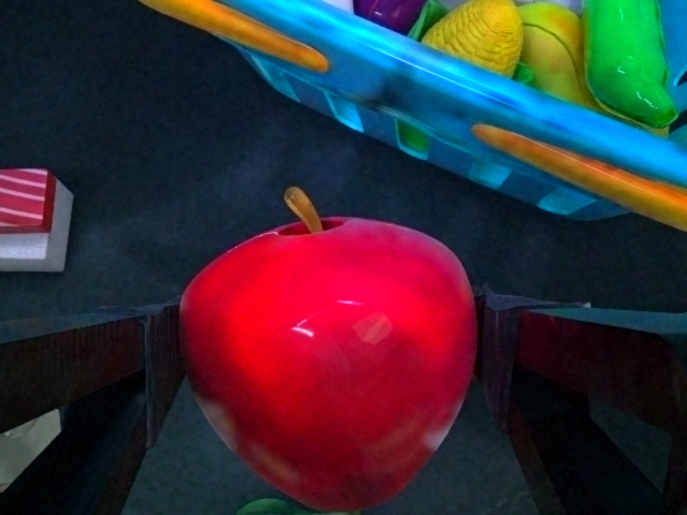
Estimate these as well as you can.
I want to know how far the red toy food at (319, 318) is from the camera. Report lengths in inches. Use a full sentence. The estimated depth of the red toy food at (319, 318) from the camera is 4.3 in.
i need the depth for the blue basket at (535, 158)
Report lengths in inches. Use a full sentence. The camera is separated from the blue basket at (535, 158) by 7.8 in.
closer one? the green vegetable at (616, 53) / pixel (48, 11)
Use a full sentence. Measured from the camera, the closer of the green vegetable at (616, 53) and pixel (48, 11) is the green vegetable at (616, 53).
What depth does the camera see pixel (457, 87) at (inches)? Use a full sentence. The distance between the lens and pixel (457, 87) is 7.5 in.
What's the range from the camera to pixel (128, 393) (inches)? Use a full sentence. The z-distance from the camera to pixel (128, 393) is 4.9 in.
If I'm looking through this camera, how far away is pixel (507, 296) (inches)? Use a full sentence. Looking through the camera, pixel (507, 296) is about 5.3 in away.
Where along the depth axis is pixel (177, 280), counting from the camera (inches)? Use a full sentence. Looking through the camera, pixel (177, 280) is about 12.4 in away.
